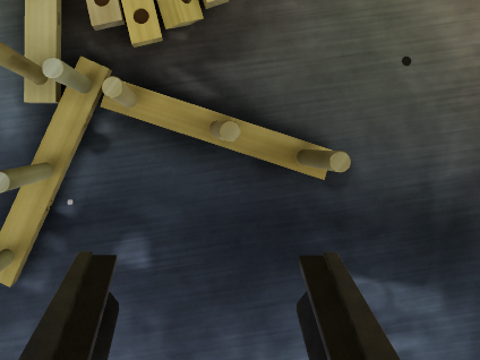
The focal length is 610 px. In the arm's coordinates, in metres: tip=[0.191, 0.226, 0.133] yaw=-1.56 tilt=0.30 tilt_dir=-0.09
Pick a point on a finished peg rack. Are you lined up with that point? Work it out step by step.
Finished peg rack: at (151, 104)
Where the gripper would land: (197, 209)
Offset right in the picture ≈ -0.027 m
Offset up in the picture ≈ 0.062 m
Picture right, in the arm's axes = (cos(yaw), sin(yaw)) = (cos(-1.56), sin(-1.56)) = (0.011, -1.000)
Picture up, in the arm's axes = (-sin(yaw), cos(yaw)) = (1.000, 0.011)
Move = offset right × picture right + offset up × picture up = -0.027 × (0.011, -1.000) + 0.062 × (1.000, 0.011) = (0.062, 0.028) m
Target = tip + move = (0.191, 0.226) + (0.062, 0.028) = (0.253, 0.254) m
Distance to move = √(0.062² + 0.028²) = 0.068 m
Lined up (within 0.02 m)? 0.068 ≥ 0.02, so no
